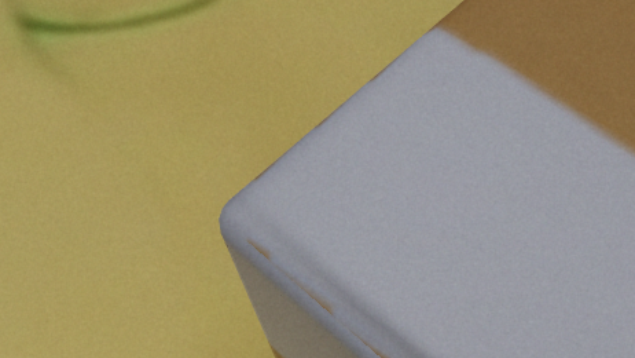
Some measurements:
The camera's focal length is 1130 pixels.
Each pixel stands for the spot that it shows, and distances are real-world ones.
est. distance the spot at pixel (550, 223) to the spot at pixel (505, 226):
0.004 meters
3D dist the spot at pixel (514, 98) to the spot at pixel (564, 35):
0.010 meters
depth at the spot at pixel (564, 35):
0.121 meters
depth at the spot at pixel (514, 98):
0.117 meters
the spot at pixel (550, 223) observed depth:
0.109 meters
